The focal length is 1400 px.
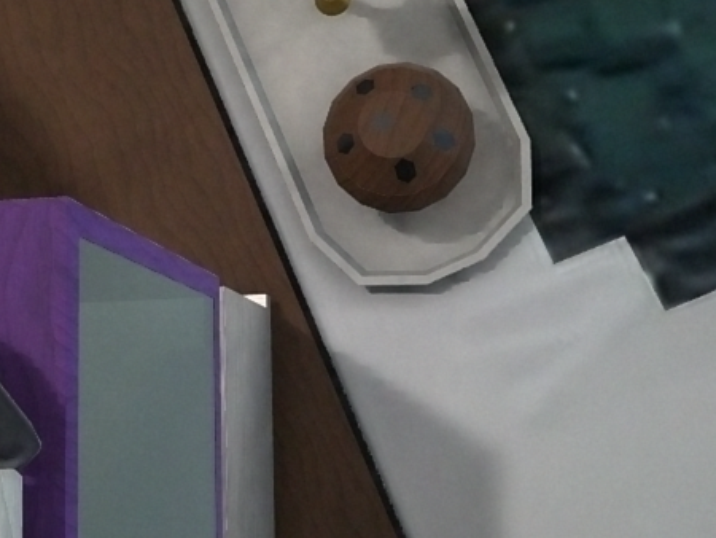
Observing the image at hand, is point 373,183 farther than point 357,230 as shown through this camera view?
No

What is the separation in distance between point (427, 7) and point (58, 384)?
9.68 inches

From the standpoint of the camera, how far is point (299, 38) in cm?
48.3

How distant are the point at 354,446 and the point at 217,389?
80 mm

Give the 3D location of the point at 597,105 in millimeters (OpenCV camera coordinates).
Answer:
(79, -54, 467)

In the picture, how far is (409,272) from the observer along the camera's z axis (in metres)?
0.462

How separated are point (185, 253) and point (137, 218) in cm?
2.2

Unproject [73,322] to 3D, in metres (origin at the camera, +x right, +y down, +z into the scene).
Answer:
(-0.057, 0.011, 0.281)

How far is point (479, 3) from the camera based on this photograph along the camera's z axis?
0.478 m

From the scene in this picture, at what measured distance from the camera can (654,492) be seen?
44.7 centimetres

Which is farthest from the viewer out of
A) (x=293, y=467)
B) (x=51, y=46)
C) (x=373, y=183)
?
(x=51, y=46)

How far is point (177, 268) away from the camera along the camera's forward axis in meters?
0.360

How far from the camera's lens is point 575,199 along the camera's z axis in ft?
1.521

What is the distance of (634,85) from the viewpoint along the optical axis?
1.530 feet

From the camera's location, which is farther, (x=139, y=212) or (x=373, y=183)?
(x=139, y=212)

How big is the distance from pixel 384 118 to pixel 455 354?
8.4cm

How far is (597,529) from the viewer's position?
0.448 m
